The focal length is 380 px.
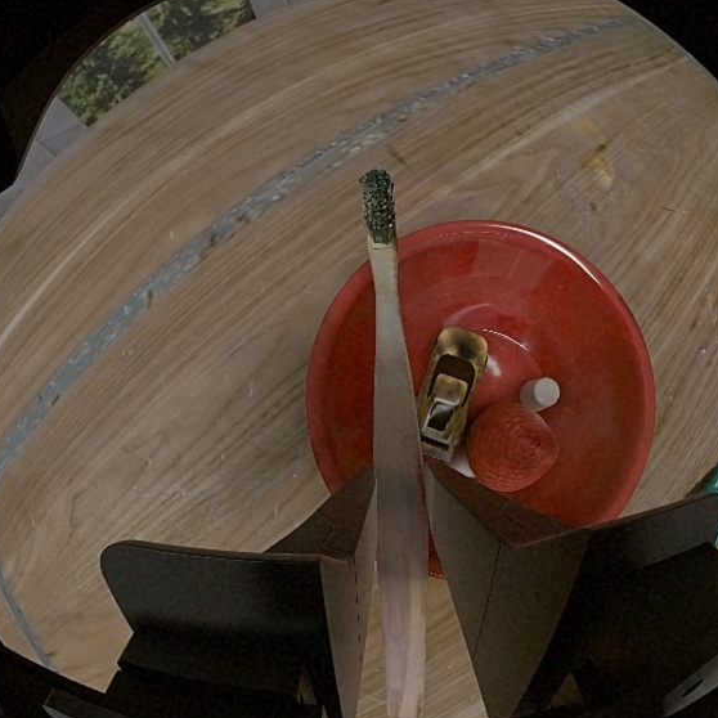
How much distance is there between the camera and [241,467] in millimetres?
206

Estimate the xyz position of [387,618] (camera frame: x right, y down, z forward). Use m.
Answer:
(0.009, 0.078, 0.096)

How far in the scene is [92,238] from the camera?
0.832 ft

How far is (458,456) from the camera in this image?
192 millimetres

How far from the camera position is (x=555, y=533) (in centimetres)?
5.5

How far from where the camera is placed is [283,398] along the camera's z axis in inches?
8.38

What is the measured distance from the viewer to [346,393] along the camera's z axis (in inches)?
6.92

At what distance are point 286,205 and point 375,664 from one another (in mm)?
297

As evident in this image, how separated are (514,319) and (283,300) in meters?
0.135

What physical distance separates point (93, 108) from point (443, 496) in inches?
18.91

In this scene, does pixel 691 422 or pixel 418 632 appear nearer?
pixel 418 632

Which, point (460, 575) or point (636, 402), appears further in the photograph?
point (636, 402)

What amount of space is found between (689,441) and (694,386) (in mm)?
39

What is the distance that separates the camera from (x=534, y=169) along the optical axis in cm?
23.6

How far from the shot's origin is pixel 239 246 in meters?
0.237

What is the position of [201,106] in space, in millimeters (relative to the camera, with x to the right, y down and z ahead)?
(-143, -232, 277)

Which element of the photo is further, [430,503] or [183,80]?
[183,80]
